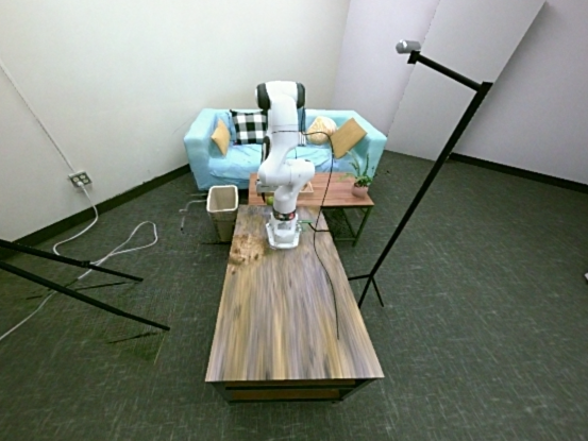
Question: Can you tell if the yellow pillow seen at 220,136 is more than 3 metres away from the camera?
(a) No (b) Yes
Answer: (a) No

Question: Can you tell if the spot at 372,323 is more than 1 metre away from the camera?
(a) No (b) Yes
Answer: (b) Yes

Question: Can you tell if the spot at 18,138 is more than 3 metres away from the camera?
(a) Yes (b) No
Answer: (b) No

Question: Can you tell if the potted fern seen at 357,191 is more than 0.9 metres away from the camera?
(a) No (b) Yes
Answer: (b) Yes

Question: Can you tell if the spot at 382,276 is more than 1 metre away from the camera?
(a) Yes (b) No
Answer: (a) Yes

